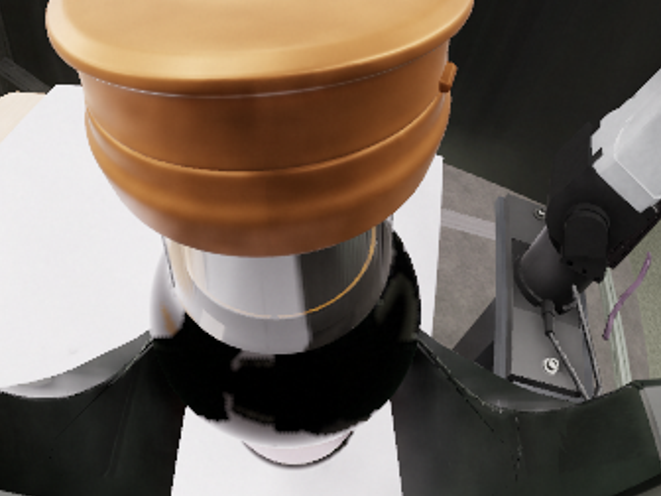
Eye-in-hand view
depth at the soy sauce bottle seen at (x=248, y=79) - 0.03 m
farthest of the spot at (x=246, y=52) and the spot at (x=60, y=473) - the spot at (x=60, y=473)
depth separation the spot at (x=292, y=213) to the spot at (x=63, y=235) - 0.33 m
farther object (the spot at (x=4, y=374) | the spot at (x=197, y=351)) - the spot at (x=4, y=374)
the spot at (x=642, y=443) range from camera - 0.03 m
range the soy sauce bottle seen at (x=248, y=79) to the spot at (x=4, y=374) - 0.37 m
